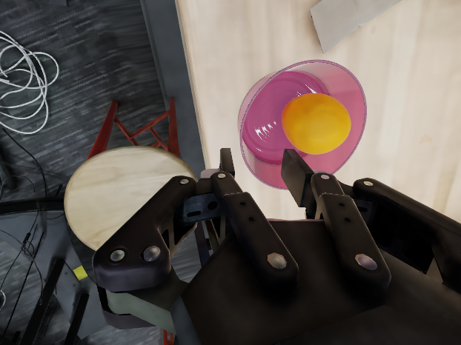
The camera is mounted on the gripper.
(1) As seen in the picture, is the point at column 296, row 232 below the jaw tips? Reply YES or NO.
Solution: YES
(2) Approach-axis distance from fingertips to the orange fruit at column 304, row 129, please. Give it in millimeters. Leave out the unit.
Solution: 48
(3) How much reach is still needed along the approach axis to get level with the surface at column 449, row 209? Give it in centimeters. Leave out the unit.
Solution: 15.5
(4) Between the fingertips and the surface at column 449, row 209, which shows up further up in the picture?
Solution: the fingertips
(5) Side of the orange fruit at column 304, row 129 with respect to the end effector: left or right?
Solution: right
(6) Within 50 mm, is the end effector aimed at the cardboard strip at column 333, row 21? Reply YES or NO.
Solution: NO
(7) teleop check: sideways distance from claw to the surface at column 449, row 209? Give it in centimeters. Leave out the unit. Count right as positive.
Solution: 33.2
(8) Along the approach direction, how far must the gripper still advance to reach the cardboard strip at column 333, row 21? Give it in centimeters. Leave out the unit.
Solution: 9.2
